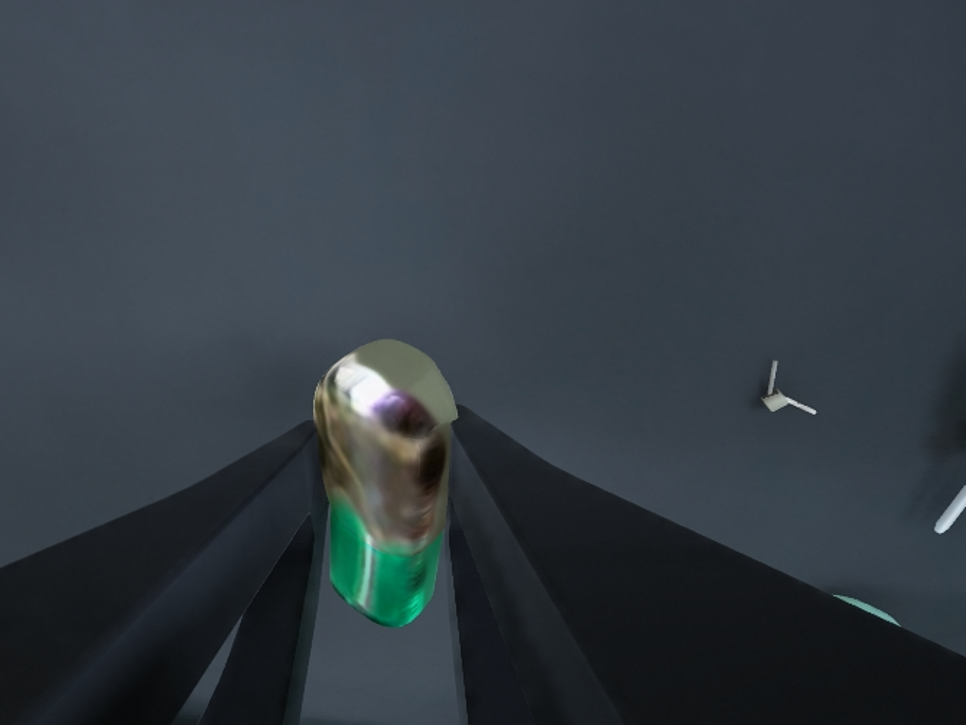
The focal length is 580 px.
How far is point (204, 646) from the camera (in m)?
0.041
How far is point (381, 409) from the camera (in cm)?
6.8
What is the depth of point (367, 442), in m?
0.071
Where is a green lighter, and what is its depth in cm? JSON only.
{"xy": [379, 558], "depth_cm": 7.9}
